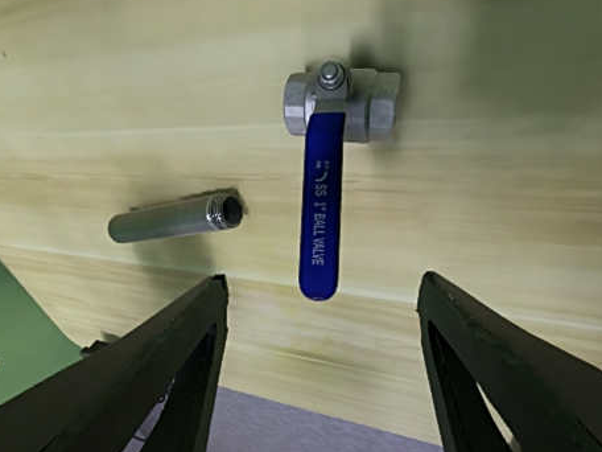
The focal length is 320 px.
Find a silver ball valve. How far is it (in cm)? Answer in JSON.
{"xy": [353, 115], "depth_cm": 17.4}
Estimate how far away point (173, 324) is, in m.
0.068
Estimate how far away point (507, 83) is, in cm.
18.1
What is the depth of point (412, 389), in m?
0.375
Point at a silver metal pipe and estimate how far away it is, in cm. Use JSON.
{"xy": [167, 217], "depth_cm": 29.2}
